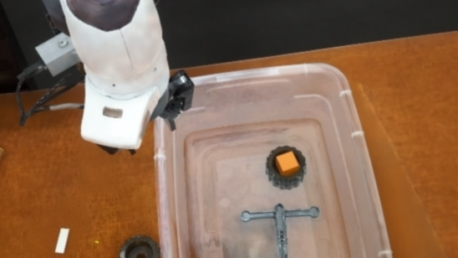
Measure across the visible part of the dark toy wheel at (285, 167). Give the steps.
True size ≈ 6.4 cm
Edge pixels: (285, 145), (285, 189)
Size in the image = 189 − 145 = 44 px
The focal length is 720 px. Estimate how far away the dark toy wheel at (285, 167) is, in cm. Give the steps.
Depth = focal length × true size / size in the image = 720 × 6.4 / 44 = 104.7 cm
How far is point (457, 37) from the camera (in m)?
1.235
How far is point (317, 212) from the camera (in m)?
1.038
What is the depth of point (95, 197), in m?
1.093
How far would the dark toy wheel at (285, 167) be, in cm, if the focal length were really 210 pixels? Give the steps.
Depth = focal length × true size / size in the image = 210 × 6.4 / 44 = 30.5 cm
